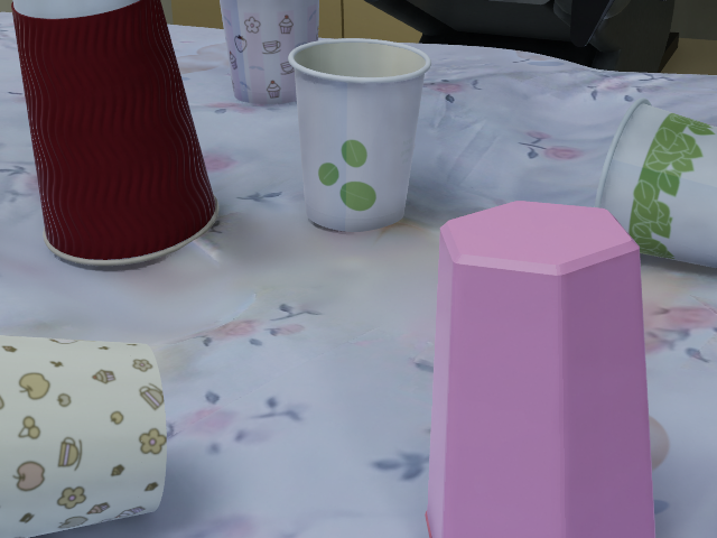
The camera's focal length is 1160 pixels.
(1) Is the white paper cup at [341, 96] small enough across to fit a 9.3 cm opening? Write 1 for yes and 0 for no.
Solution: 1
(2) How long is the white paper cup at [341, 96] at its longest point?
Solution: Approx. 10.1 cm.
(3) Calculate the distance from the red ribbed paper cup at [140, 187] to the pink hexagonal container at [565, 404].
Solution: Approx. 29.6 cm.
